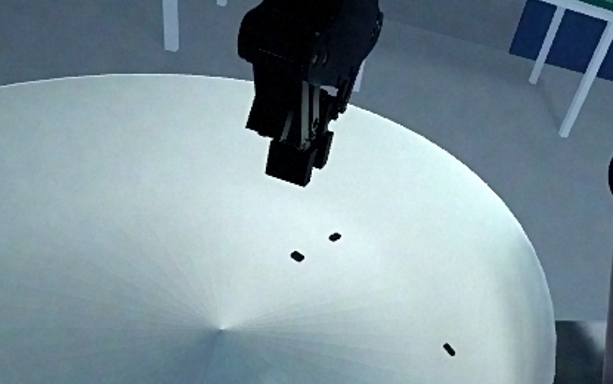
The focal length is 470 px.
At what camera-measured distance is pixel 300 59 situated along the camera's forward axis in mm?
169

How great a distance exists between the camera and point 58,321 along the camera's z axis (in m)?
0.250

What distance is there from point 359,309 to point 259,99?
12.7 cm

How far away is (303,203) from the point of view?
0.333 meters

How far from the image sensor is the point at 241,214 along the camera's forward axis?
1.036 ft

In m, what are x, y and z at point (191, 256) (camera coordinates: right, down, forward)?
(-0.049, 0.033, 0.282)

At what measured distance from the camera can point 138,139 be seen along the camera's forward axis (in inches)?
12.55

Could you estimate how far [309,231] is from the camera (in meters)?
0.307

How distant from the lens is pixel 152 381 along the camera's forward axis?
22.3cm

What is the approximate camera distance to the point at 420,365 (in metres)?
0.234

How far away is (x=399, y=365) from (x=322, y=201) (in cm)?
13.4

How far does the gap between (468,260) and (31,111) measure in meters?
0.227

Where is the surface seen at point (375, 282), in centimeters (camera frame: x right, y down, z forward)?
(4.4, 5.2, 27.5)

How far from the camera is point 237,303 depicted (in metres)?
0.253

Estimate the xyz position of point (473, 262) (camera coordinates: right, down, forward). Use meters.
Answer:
(0.098, 0.042, 0.261)
